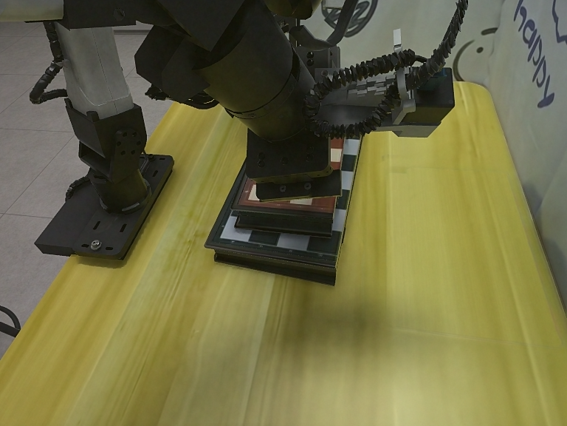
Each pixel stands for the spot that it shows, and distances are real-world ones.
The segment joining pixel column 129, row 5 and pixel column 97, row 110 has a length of 336 millimeters.
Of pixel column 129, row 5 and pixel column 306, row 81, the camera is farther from pixel column 306, row 81.
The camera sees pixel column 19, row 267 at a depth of 1464 millimeters.
